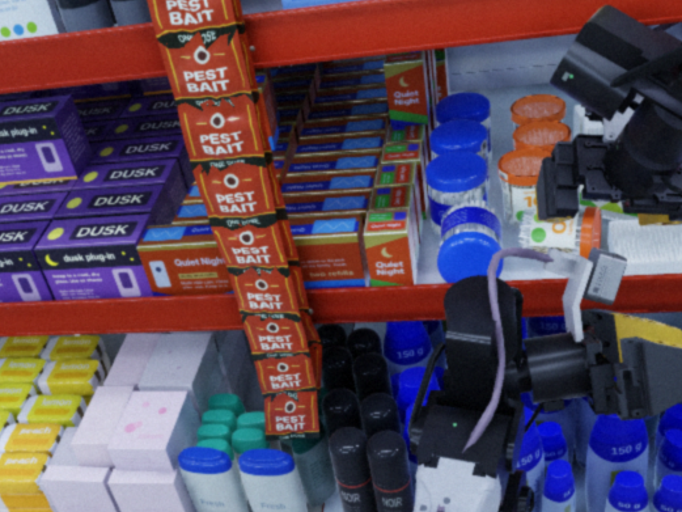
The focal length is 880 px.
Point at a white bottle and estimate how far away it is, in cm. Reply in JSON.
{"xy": [266, 485], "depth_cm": 108.0}
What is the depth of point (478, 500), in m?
0.666
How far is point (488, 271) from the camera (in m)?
0.699
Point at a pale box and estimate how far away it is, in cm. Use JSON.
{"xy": [179, 372], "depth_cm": 118.5}
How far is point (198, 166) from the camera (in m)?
0.878
